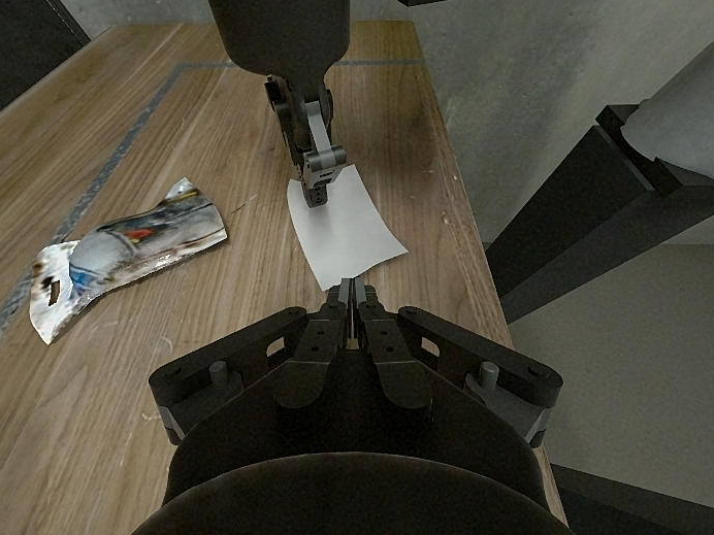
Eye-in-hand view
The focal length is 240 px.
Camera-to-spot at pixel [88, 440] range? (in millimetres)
172 millimetres

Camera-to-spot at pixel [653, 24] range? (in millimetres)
626 millimetres

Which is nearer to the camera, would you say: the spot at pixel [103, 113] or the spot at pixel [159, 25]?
the spot at pixel [103, 113]

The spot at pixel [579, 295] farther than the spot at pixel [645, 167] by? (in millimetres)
876 millimetres

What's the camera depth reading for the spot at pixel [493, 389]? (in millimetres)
78 millimetres

